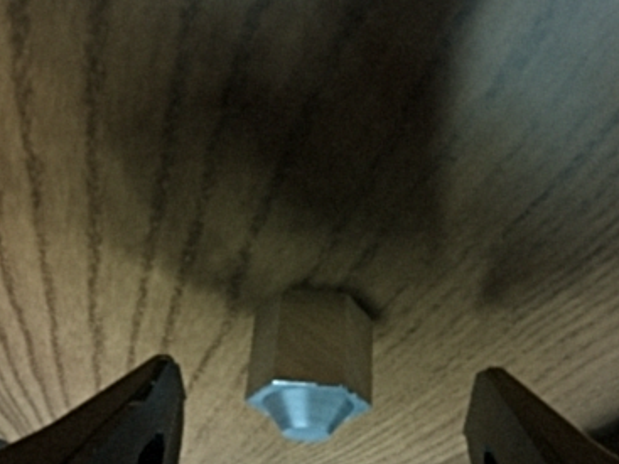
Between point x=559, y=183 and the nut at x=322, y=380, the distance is 5.3 centimeters.
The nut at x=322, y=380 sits 10.2 centimeters from the camera.
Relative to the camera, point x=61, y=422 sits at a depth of 6.8 centimeters.
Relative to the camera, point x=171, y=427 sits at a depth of 9.4 centimeters.
